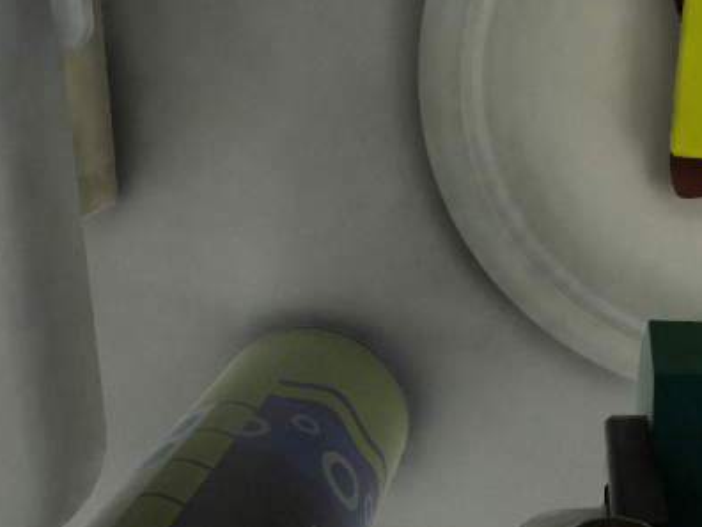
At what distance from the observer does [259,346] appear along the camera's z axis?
0.281 meters

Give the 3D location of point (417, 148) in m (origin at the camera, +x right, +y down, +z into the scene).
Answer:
(0.018, -0.028, 0.275)

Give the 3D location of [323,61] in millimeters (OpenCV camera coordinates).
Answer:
(-5, -48, 275)

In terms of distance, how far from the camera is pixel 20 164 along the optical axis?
13.4 centimetres

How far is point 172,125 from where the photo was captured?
28.8 cm

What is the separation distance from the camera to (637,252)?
26.6 centimetres

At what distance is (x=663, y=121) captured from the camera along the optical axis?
25.7 centimetres

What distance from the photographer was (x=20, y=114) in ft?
0.438

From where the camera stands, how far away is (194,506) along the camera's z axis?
199mm

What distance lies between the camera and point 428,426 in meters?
0.295

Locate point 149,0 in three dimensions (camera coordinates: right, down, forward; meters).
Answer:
(-0.045, -0.062, 0.281)

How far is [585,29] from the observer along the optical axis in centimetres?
25.5

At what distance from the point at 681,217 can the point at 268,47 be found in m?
0.108
